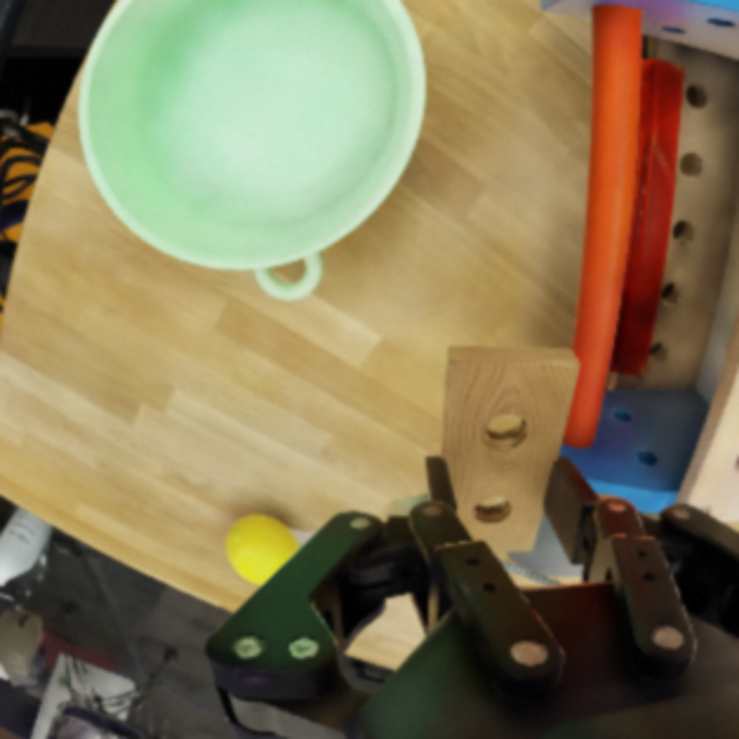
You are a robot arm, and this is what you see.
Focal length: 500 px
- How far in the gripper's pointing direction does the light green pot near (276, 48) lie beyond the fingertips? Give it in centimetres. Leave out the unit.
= 8.7
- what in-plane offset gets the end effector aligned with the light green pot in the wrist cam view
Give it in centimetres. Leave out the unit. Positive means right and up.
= -9.5, +19.0
